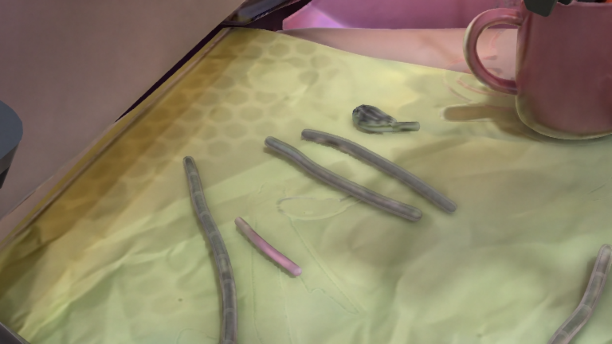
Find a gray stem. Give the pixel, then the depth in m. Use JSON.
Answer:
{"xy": [231, 294], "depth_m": 0.587}

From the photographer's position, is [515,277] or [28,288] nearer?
[515,277]

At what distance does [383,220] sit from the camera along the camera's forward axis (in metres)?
0.64

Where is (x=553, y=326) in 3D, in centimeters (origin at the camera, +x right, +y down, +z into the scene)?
(13.0, 8.1, 54.0)

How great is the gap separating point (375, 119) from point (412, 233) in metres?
0.13

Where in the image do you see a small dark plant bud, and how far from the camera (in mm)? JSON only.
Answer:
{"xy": [365, 119], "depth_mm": 738}

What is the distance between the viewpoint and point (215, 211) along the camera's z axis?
678 millimetres

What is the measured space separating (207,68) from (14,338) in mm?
721

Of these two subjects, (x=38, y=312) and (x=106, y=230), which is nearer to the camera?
(x=38, y=312)

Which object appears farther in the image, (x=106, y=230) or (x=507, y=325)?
(x=106, y=230)

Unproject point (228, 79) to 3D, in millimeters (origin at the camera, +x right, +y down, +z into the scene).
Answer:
(-62, -74, 817)

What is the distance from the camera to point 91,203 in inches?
27.59

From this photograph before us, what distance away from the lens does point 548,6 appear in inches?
22.16

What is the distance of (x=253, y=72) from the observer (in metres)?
0.82

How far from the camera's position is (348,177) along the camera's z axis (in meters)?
0.69

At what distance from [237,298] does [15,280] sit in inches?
5.87

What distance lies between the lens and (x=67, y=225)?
685mm

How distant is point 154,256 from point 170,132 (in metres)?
0.14

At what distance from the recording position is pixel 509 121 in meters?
0.72
